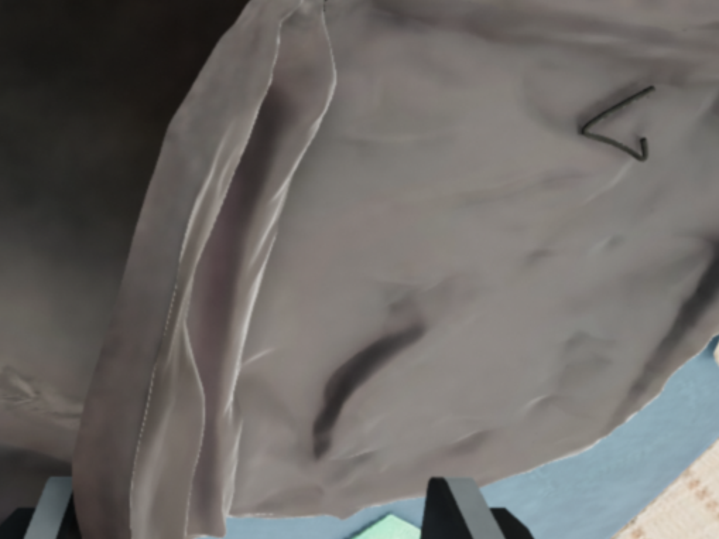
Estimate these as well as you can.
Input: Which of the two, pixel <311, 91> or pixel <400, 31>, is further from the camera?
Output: pixel <400, 31>
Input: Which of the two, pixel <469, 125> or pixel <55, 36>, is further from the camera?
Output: pixel <469, 125>
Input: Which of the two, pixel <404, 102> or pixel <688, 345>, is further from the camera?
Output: pixel <688, 345>
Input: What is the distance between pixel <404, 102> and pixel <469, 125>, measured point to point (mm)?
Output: 30
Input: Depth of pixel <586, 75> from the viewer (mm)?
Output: 270
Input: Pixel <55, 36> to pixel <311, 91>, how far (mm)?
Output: 78
